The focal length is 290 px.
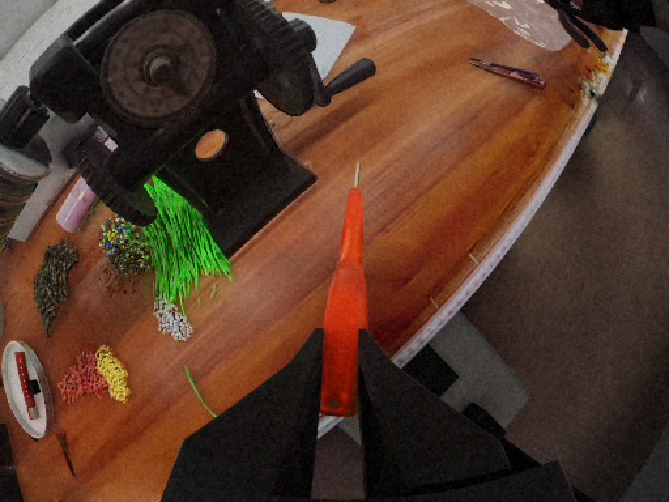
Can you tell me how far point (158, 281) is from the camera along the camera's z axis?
198 millimetres

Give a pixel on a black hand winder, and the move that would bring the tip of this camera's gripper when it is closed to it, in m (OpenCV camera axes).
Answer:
(137, 83), offset (-0.083, -0.105, -0.027)

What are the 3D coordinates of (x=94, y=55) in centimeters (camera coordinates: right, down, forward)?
(-9.9, -8.0, 7.0)

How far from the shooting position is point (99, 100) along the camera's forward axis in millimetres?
81

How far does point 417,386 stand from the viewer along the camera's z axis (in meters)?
0.063

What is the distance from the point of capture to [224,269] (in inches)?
7.86

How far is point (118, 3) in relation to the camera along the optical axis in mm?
64

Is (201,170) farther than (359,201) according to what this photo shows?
Yes

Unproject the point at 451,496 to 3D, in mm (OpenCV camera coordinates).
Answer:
(18, 37, 30)

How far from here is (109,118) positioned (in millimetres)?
88

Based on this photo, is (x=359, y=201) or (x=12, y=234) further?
(x=12, y=234)

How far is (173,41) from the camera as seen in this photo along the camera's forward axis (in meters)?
0.083

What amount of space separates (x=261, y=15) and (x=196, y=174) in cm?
12.3

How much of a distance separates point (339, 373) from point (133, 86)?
144 mm

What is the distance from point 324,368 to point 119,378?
204 mm

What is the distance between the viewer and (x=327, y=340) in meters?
0.108

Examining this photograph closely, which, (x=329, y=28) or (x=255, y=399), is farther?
(x=329, y=28)

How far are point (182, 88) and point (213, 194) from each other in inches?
4.03
